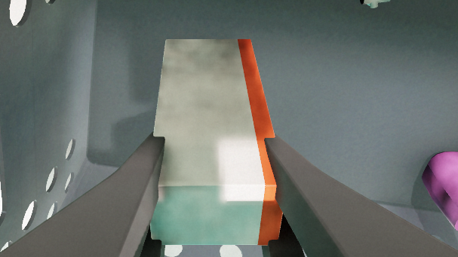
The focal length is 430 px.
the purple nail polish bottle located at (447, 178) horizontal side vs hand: right
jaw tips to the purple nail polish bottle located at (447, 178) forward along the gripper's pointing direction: 0.067 m
